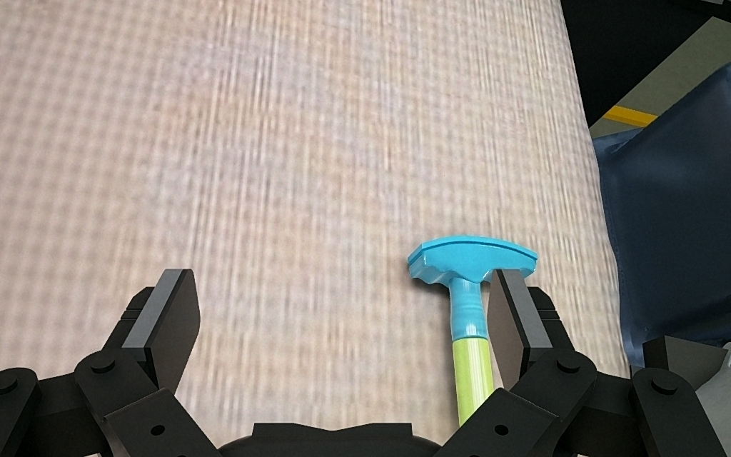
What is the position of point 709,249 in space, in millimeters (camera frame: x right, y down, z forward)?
(275, 17, 483)

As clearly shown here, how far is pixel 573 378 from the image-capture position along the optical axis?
0.417ft

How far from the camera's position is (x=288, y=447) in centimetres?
11.2

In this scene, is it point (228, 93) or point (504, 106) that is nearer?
point (228, 93)

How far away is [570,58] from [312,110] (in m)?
0.220

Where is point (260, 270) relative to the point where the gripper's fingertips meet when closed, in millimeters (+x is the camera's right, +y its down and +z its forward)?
(-48, 5, 132)

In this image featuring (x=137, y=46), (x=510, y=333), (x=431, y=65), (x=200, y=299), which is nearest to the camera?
(x=510, y=333)

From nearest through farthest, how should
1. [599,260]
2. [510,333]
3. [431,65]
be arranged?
[510,333] < [599,260] < [431,65]

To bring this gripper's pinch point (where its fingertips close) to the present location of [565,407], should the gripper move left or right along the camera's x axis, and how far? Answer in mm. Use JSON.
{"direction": "right", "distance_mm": 46}

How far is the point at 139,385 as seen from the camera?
0.411ft

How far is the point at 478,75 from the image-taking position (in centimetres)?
42.2

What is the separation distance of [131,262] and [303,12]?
0.665ft

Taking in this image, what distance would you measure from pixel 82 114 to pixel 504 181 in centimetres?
25.1

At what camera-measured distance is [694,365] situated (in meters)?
0.350

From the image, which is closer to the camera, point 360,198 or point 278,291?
point 278,291

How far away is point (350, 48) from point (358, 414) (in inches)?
9.13

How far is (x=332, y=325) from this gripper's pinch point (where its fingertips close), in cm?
13.6

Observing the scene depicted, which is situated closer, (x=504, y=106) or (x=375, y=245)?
(x=375, y=245)

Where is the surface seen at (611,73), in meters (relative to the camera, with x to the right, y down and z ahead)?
(0.263, -0.166, 0.644)

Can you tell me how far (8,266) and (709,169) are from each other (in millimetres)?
499

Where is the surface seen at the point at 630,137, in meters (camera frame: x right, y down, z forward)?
(0.276, -0.095, 0.627)

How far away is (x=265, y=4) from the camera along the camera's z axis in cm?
39.0

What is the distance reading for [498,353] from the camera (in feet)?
0.537

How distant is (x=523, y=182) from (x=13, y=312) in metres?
0.296

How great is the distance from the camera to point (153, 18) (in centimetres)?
35.9

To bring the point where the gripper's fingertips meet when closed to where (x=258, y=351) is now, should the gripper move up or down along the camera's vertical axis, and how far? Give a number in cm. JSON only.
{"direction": "down", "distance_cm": 4.4}

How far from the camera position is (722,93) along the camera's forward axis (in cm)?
49.1
